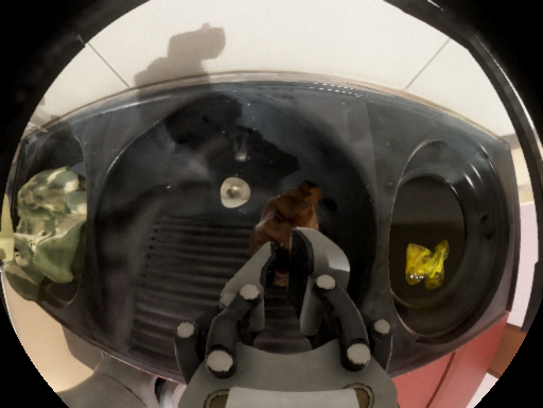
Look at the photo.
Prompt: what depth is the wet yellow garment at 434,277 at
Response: roughly 13 inches

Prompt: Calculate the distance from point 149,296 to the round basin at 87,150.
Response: roughly 12 inches

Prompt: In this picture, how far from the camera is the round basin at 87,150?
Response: roughly 10 inches

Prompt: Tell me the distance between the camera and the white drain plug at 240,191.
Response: roughly 16 inches

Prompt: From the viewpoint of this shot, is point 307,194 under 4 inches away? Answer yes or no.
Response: no

